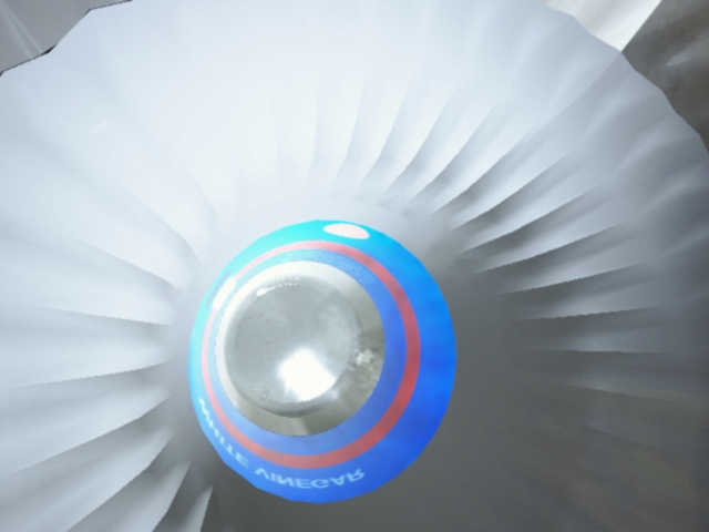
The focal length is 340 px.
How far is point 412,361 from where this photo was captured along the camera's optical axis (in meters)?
0.12

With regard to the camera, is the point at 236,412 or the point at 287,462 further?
the point at 236,412

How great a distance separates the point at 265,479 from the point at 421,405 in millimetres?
47

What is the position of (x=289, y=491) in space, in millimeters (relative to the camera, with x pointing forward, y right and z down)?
(80, -15, 53)

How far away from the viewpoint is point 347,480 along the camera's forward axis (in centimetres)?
8.9

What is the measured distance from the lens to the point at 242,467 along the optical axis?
8.0cm

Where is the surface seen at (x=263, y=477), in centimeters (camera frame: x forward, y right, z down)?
(8.2, -2.2, 5.1)

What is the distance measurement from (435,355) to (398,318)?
0.03 metres

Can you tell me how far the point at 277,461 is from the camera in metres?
0.10

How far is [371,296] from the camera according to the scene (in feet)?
0.48

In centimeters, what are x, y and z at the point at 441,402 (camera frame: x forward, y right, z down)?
(9.3, 2.4, 3.7)

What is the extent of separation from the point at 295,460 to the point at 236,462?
0.03 meters

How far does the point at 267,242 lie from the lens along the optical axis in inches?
3.69

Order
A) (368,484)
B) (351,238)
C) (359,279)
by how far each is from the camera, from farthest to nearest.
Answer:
1. (359,279)
2. (351,238)
3. (368,484)

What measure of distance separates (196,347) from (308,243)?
4.6 centimetres

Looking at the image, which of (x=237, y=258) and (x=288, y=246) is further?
(x=288, y=246)

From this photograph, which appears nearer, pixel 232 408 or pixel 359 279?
pixel 232 408

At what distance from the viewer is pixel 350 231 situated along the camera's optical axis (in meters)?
0.10

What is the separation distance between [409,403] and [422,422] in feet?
0.04

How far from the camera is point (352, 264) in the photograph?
0.13 meters

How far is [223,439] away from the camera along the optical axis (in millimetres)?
85

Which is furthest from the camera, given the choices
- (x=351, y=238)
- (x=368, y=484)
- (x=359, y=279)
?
(x=359, y=279)
